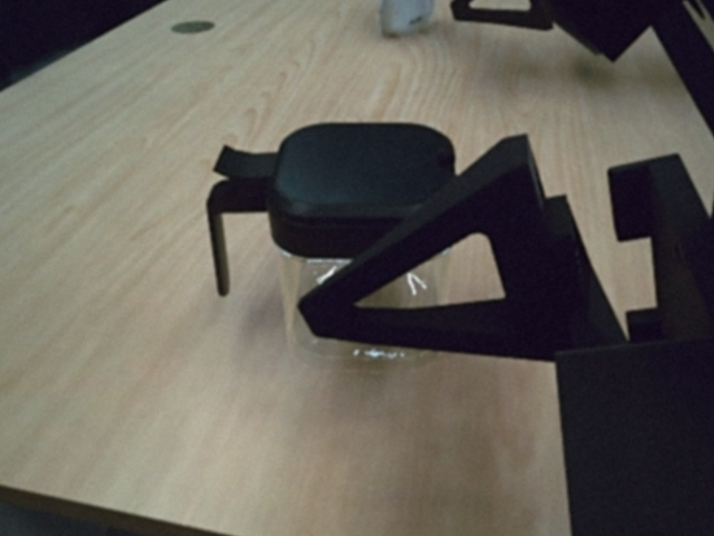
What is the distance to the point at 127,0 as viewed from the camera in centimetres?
160.1

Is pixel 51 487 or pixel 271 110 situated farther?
pixel 271 110

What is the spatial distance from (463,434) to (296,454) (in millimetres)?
67

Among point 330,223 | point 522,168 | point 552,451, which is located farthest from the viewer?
point 552,451

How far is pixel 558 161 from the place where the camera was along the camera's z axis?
1.300 ft

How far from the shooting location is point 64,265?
0.316 m

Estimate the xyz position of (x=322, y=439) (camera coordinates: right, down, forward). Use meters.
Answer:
(-0.014, 0.069, 0.225)

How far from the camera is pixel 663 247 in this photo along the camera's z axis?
113 mm

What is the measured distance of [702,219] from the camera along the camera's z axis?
0.096m

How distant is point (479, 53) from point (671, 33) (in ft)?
4.357

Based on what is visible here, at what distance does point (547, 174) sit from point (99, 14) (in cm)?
163.1

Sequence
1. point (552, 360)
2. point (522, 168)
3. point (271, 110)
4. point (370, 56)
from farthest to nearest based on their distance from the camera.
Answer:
1. point (370, 56)
2. point (271, 110)
3. point (552, 360)
4. point (522, 168)

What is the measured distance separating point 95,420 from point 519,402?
17.8 centimetres

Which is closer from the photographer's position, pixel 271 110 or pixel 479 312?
pixel 479 312

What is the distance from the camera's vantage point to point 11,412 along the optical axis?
0.238m

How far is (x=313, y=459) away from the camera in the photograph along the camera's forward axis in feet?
0.715

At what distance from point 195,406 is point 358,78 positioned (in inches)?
14.89

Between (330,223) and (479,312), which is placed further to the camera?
(330,223)

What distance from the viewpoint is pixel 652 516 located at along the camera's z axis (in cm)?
6.3

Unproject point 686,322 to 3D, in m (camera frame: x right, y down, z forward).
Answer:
(0.059, 0.010, 0.101)

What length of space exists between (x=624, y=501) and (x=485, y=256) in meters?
0.254

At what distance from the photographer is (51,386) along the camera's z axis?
0.249 m

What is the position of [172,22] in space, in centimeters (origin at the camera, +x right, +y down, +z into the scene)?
(-21.9, -29.2, 67.6)
